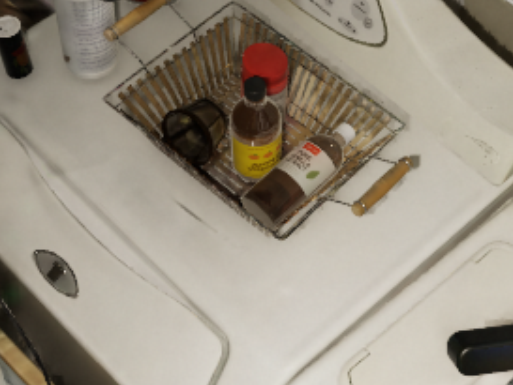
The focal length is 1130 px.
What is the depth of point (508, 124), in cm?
156.7
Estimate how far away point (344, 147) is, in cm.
159.8
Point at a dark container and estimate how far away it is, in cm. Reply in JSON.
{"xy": [200, 139], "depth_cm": 159.5}
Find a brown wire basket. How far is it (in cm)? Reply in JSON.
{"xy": [388, 179], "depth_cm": 141.5}
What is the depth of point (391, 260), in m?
1.52
